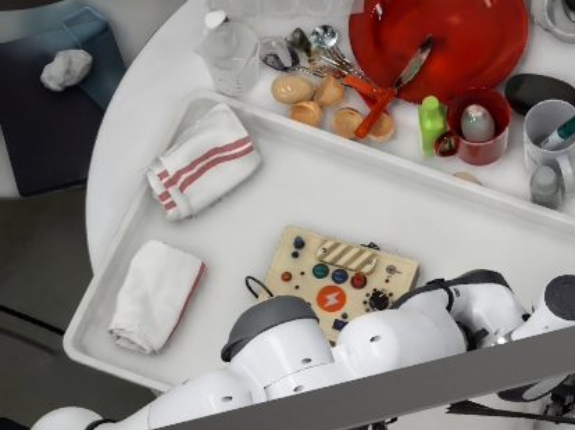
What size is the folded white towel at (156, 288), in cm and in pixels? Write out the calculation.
Real size ≈ 15.3 cm
Edge pixels: (127, 348), (177, 248)
Apparent size = sqrt((177 - 127)^2 + (348 - 248)^2) = 112 px
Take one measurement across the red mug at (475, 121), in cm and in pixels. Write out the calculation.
Real size ≈ 11.1 cm
Edge pixels: (465, 163), (484, 87)
Apparent size = sqrt((484 - 465)^2 + (163 - 87)^2) = 78 px
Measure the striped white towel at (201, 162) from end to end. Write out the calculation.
Real size ≈ 15.9 cm
Edge pixels: (155, 198), (245, 130)
Apparent size = sqrt((245 - 155)^2 + (198 - 130)^2) = 113 px
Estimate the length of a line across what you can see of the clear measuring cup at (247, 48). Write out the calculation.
Real size ≈ 9.8 cm
Edge pixels: (209, 71), (269, 36)
Apparent size = sqrt((269 - 209)^2 + (71 - 36)^2) = 69 px
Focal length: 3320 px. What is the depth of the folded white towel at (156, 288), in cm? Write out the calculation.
Depth = focal length * real size / apparent size = 3320 * 15.3 / 112 = 453.5 cm
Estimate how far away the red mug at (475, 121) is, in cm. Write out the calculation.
Depth = focal length * real size / apparent size = 3320 * 11.1 / 78 = 472.5 cm
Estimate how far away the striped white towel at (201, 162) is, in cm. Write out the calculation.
Depth = focal length * real size / apparent size = 3320 * 15.9 / 113 = 467.2 cm
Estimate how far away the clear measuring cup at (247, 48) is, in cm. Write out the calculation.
Depth = focal length * real size / apparent size = 3320 * 9.8 / 69 = 471.5 cm
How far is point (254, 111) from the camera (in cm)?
469.7
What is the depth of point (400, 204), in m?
4.65
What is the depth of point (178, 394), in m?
3.89
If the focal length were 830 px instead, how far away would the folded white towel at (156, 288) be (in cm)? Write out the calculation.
Depth = focal length * real size / apparent size = 830 * 15.3 / 112 = 113.4 cm
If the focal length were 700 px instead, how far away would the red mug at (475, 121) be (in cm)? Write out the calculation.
Depth = focal length * real size / apparent size = 700 * 11.1 / 78 = 99.6 cm
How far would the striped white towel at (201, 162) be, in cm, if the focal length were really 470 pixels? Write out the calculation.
Depth = focal length * real size / apparent size = 470 * 15.9 / 113 = 66.1 cm
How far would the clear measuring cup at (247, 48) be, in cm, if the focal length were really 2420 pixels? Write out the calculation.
Depth = focal length * real size / apparent size = 2420 * 9.8 / 69 = 343.7 cm
